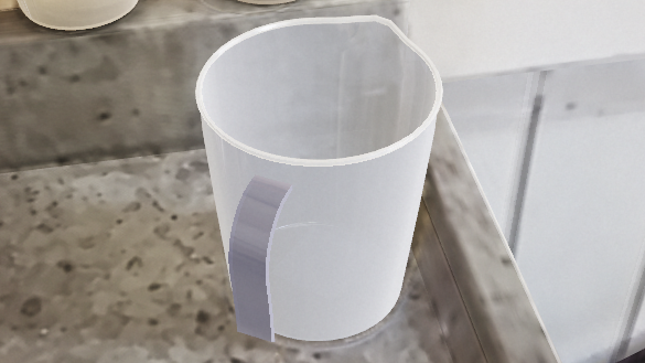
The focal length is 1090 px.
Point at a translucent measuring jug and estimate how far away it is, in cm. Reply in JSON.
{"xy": [324, 205], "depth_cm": 38.4}
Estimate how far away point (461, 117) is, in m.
0.64
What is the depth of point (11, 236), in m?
0.51
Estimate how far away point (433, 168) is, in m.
0.50
